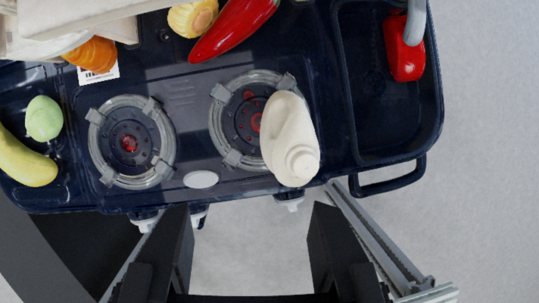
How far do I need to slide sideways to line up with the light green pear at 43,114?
left 16.5 cm
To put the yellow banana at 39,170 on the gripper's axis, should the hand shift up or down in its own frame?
down
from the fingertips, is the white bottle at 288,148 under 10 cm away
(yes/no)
yes
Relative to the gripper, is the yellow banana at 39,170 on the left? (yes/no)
yes
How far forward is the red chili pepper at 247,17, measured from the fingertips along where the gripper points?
about 13.2 cm
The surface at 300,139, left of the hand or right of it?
right
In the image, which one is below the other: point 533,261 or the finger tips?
point 533,261
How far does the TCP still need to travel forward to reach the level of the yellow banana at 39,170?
about 8.5 cm
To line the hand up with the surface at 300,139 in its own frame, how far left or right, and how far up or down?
right 2.6 cm, up 1.5 cm
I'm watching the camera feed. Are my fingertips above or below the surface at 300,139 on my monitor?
below
